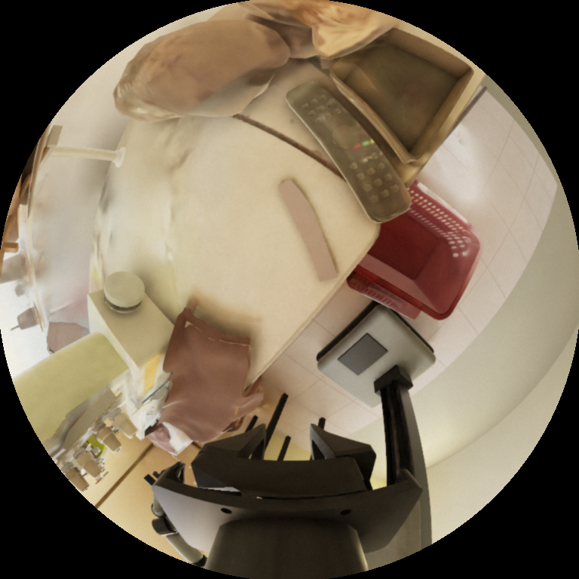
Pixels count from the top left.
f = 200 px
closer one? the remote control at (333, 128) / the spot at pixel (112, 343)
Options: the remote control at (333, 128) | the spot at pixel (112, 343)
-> the remote control at (333, 128)
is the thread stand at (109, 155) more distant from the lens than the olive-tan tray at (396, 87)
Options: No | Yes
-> Yes
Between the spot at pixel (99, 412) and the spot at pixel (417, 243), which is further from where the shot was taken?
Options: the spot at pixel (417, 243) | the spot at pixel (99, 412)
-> the spot at pixel (417, 243)
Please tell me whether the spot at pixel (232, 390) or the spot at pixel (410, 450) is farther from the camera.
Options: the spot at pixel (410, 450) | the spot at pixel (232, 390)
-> the spot at pixel (410, 450)
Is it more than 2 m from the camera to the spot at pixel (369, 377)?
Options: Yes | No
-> No
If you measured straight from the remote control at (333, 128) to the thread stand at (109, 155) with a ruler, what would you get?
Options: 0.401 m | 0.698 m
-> 0.401 m
